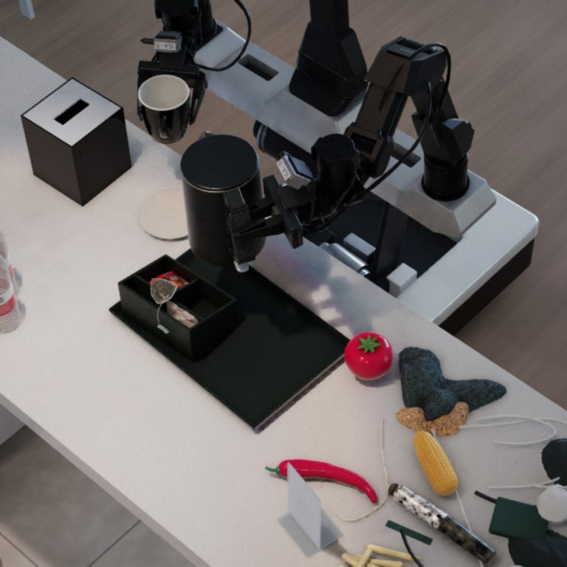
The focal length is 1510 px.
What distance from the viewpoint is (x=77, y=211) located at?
108.23 inches

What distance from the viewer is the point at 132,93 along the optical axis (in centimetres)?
410.3

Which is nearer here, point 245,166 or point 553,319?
point 245,166

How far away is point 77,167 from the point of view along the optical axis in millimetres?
2683

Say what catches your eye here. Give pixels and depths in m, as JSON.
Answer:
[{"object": "folded card", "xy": [306, 511], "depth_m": 2.233}, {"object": "black kettle", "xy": [224, 186], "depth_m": 2.315}, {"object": "yellow corn", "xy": [430, 458], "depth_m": 2.337}]

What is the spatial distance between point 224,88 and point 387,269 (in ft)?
1.96

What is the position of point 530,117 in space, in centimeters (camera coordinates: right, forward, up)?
(65.3, 400.1, 44.0)

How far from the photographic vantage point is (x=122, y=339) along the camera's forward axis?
8.385 feet

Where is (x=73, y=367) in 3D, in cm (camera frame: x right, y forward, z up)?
(-35.0, 252.0, -14.0)

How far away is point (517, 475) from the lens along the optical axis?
7.743 feet

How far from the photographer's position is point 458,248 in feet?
11.32

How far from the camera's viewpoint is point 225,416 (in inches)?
96.33

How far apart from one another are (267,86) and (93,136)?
519mm

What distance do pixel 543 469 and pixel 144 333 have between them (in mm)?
700

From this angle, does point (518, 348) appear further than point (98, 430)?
Yes

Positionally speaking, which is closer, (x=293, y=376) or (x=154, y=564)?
(x=293, y=376)

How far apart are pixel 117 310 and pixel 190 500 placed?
401 millimetres

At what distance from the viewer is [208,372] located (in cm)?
250.0
